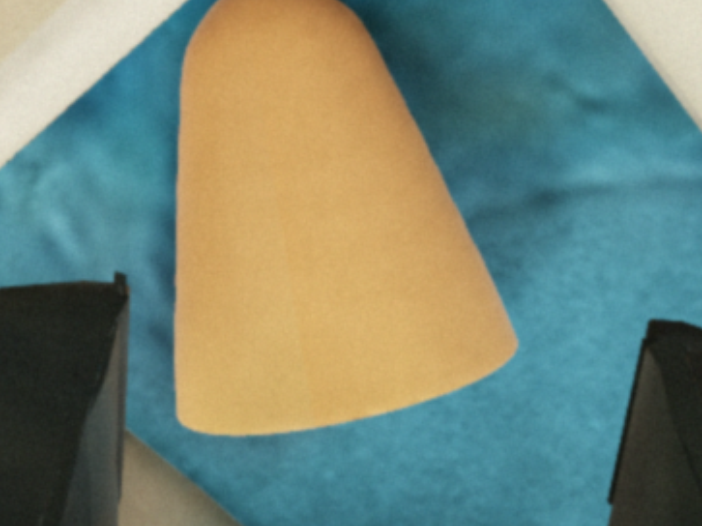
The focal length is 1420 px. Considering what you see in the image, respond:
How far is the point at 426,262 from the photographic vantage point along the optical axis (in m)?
0.139

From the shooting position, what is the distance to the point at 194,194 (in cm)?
14.1

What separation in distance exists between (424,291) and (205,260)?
0.022 meters

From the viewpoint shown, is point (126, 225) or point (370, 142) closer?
point (370, 142)

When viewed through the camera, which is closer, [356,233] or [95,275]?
[356,233]

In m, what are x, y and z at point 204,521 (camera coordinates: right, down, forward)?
(-0.018, 0.032, 0.176)

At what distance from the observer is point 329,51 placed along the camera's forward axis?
0.139 m

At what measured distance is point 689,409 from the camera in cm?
10.7

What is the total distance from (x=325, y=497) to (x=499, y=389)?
26mm

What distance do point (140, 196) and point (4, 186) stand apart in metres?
0.015

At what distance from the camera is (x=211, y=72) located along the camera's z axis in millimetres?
140

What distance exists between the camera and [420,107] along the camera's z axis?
0.153 metres

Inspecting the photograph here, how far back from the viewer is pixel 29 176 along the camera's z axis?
6.21 inches

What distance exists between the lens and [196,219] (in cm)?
14.1

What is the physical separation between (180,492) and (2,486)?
8.1cm

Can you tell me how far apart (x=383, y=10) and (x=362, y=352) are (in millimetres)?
36

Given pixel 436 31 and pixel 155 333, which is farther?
pixel 155 333

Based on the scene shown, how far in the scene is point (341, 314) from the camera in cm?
13.4

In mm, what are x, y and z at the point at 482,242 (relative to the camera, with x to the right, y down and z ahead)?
(15, -2, 161)

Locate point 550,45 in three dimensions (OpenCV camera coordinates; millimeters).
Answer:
(20, -22, 143)

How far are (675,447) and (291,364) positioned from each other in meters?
0.042
